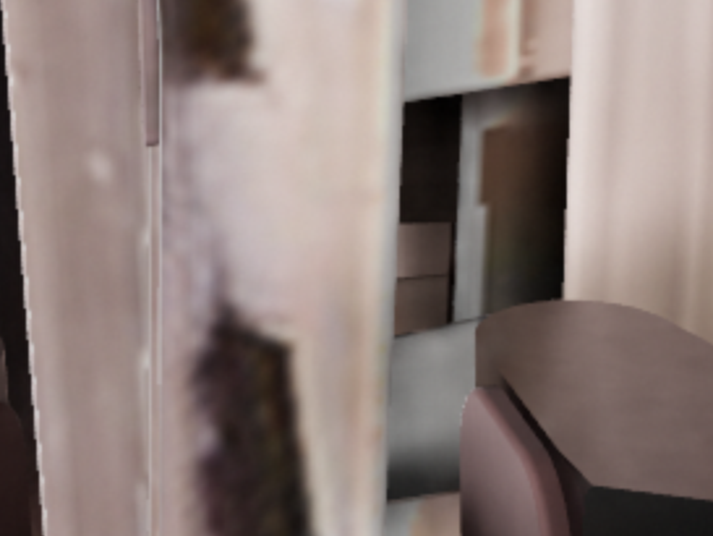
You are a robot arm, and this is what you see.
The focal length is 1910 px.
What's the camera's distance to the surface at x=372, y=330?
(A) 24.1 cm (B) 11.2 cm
A
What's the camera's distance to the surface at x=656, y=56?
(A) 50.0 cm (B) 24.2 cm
B
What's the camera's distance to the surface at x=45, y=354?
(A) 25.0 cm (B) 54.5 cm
A
